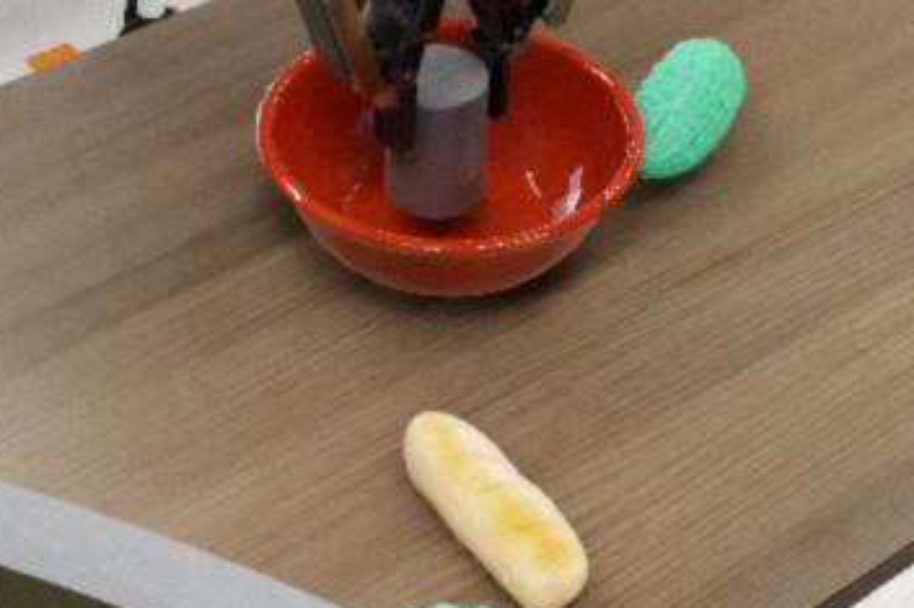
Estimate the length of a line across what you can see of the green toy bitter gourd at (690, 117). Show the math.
Real span ~ 4.2 cm
Endpoints: (650, 77), (716, 144)
Span in pixels = sqrt((716 - 650)**2 + (144 - 77)**2) = 94 px
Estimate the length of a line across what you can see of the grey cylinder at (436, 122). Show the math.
Real span ~ 7.3 cm
Endpoints: (434, 219), (439, 44)
Span in pixels = sqrt((439 - 434)**2 + (219 - 44)**2) = 175 px
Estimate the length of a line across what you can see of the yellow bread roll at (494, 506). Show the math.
Real span ~ 3.3 cm
Endpoints: (458, 540), (525, 478)
Span in pixels = sqrt((525 - 458)**2 + (540 - 478)**2) = 91 px
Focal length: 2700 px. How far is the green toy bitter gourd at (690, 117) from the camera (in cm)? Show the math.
Depth = focal length * real span / span in pixels = 2700 * 4.2 / 94 = 120.6 cm
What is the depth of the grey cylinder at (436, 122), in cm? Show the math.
Depth = focal length * real span / span in pixels = 2700 * 7.3 / 175 = 112.6 cm
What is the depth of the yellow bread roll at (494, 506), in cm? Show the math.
Depth = focal length * real span / span in pixels = 2700 * 3.3 / 91 = 97.9 cm
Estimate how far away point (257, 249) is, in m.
1.124
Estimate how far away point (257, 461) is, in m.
1.020
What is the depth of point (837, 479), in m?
1.032
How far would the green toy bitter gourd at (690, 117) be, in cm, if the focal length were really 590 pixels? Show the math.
Depth = focal length * real span / span in pixels = 590 * 4.2 / 94 = 26.4 cm
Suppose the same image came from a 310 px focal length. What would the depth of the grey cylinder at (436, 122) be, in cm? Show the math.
Depth = focal length * real span / span in pixels = 310 * 7.3 / 175 = 12.9 cm
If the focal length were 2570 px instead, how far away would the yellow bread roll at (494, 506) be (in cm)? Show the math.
Depth = focal length * real span / span in pixels = 2570 * 3.3 / 91 = 93.2 cm
